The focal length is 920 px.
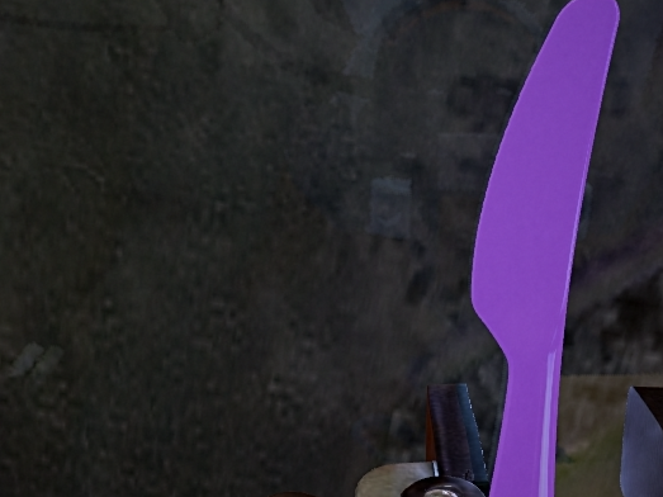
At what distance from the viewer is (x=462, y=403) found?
0.504 ft

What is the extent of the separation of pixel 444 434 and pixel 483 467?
12 mm

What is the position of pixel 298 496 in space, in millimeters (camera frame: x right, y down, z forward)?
(-4, 33, 121)

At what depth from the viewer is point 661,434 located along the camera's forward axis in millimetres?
144

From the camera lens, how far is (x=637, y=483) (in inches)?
6.19

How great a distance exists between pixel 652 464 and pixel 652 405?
1.0cm

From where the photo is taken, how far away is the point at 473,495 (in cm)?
12.1

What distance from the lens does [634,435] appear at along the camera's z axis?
6.26 inches

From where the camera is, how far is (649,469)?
0.493 ft

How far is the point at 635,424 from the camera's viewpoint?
0.158m

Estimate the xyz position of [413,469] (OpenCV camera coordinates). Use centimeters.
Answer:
(1.3, 3.4, 13.8)

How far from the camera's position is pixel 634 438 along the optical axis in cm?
15.9
